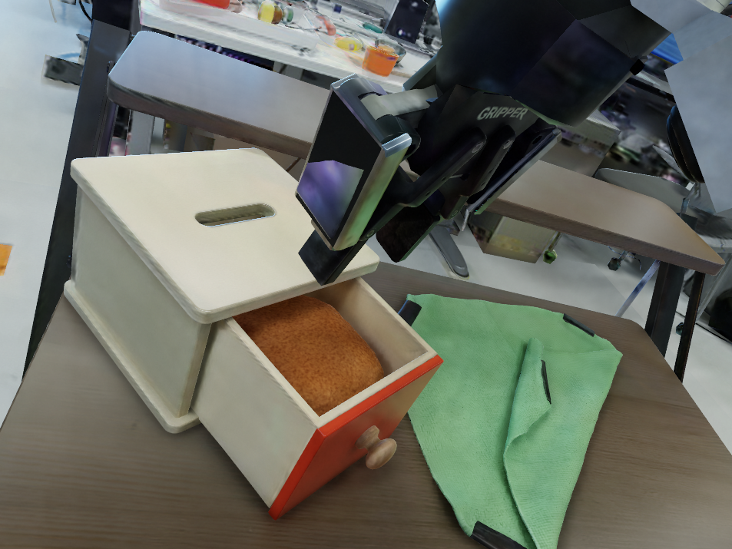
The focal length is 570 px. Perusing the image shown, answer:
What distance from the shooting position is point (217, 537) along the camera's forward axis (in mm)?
322

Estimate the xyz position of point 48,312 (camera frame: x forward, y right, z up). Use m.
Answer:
(0.512, -0.275, -0.034)

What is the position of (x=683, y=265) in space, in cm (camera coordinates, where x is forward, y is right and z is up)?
(59.8, 33.9, 1.0)

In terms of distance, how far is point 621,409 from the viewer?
553 millimetres

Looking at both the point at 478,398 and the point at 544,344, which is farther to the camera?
the point at 544,344

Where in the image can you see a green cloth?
(528, 444)

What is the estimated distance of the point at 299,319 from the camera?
380mm

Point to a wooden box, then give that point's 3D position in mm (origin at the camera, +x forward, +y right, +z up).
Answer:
[231,246], at (357, -82, 17)

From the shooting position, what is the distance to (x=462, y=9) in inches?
7.76

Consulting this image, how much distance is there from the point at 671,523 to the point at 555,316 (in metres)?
0.246

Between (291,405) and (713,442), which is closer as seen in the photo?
(291,405)

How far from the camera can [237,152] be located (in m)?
0.452

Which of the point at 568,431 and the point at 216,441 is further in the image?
the point at 568,431

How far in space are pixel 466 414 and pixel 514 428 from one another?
0.130ft

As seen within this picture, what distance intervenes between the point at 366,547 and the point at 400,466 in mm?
71

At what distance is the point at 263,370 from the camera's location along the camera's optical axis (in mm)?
311

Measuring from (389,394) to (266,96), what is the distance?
0.314 m

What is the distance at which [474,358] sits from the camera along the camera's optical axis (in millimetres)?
534

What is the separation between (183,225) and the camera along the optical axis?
1.167 feet
